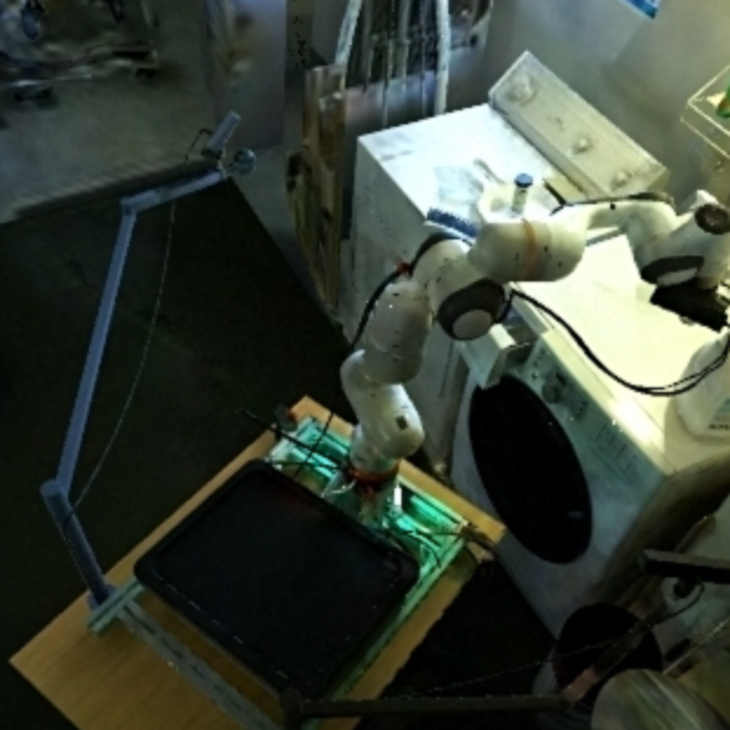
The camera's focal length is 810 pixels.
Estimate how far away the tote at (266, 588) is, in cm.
163.7
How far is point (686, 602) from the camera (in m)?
1.933
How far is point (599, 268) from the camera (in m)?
2.150
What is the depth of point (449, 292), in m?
1.353
